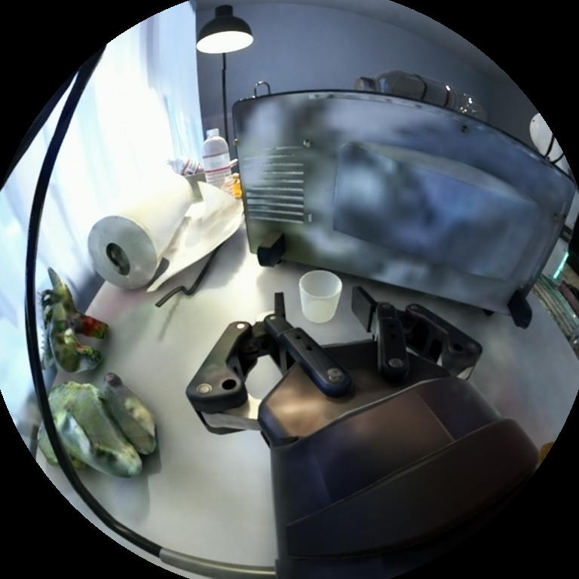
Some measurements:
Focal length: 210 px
distance from camera to the power cord at <215, 249> ... 0.316 meters
nearer the camera, the spot at pixel <507, 385> or the water bottle at <212, 146> ... The spot at pixel <507, 385>
estimated 3D distance, the spot at pixel <427, 207> to the green toy dinosaur at <70, 354> ... 0.354 meters
closer to viewer the floor lamp at <224, 64> vs the green toy dinosaur at <70, 354> ... The green toy dinosaur
est. distance the toaster oven at <315, 151> to the power cord at <215, 249> ... 0.219 meters
